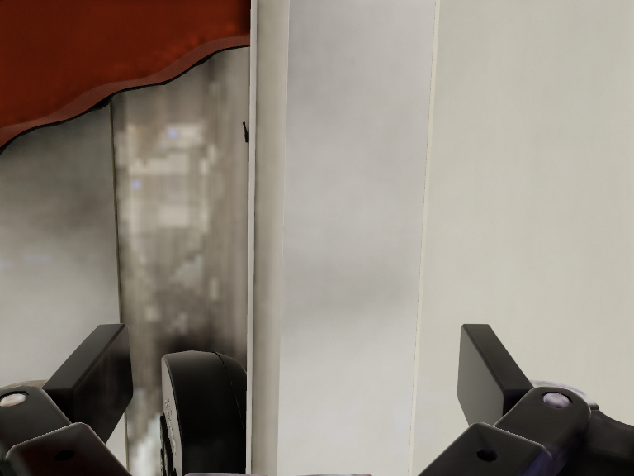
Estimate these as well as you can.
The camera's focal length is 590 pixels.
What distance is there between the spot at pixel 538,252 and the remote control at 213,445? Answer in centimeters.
17.1 centimeters.
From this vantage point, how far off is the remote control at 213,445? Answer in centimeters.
14.1 centimeters.
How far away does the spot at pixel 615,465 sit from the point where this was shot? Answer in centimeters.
10.2 centimeters.
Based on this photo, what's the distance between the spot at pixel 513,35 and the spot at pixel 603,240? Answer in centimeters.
10.3 centimeters.
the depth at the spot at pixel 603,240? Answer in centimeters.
26.4 centimeters.
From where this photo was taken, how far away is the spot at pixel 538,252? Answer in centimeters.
25.5 centimeters.
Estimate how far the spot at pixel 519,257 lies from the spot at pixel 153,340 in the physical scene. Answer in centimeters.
15.6 centimeters.
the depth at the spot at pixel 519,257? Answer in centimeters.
25.3 centimeters.
